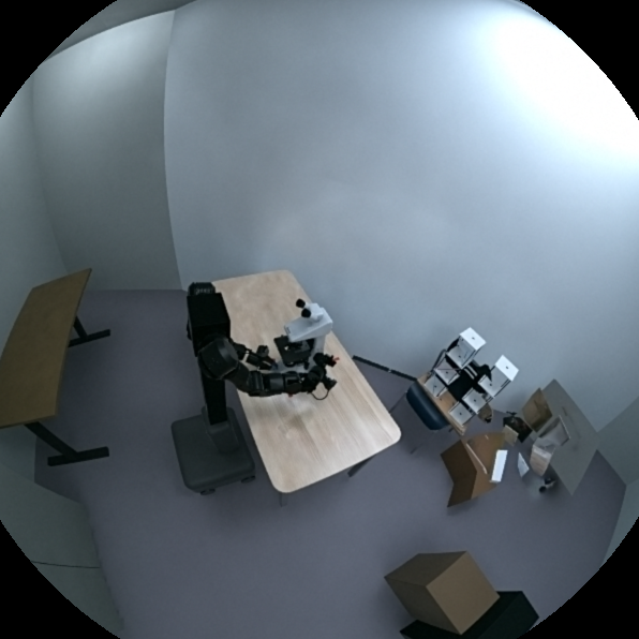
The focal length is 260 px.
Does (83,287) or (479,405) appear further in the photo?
(83,287)

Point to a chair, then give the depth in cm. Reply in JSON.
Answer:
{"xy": [414, 397], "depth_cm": 160.8}

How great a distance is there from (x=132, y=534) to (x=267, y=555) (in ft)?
2.902

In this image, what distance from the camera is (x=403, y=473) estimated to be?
1.570 meters

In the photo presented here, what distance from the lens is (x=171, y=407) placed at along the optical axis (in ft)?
5.532

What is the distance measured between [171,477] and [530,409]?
9.026ft

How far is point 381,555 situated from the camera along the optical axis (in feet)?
3.648

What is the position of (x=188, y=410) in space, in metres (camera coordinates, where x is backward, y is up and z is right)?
(-1.708, -0.685, -0.991)

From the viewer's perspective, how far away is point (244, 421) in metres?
1.735

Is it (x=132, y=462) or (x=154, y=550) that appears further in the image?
(x=132, y=462)

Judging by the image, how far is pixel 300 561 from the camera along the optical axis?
1.061 meters

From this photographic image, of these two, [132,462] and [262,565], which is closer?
[262,565]

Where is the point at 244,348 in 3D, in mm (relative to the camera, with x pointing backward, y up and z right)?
(-1111, -130, -329)

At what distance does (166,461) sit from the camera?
137.7 cm

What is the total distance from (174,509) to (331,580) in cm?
105.9

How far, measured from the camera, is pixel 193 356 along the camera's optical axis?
2.084m

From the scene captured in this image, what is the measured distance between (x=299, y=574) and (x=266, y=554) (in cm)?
23.2

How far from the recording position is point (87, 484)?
1038 millimetres
